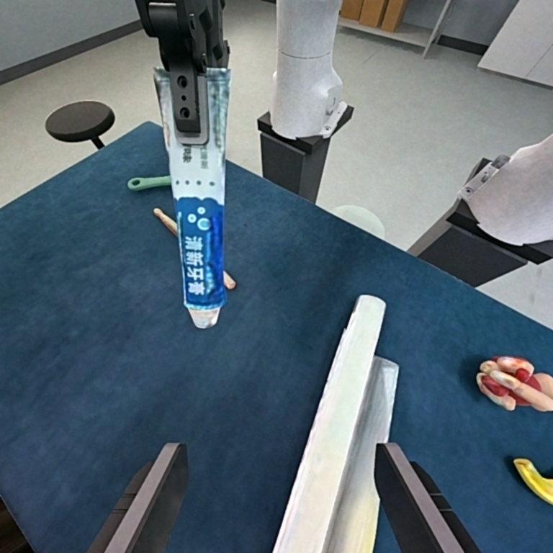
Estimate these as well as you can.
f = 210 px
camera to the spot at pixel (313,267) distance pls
382 millimetres

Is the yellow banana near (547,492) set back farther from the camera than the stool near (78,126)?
no

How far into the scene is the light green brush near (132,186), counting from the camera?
440 millimetres

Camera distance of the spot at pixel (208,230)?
159 millimetres

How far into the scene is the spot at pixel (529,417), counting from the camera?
285 millimetres

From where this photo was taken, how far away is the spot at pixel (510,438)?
275 millimetres

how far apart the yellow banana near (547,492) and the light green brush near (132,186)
765 millimetres

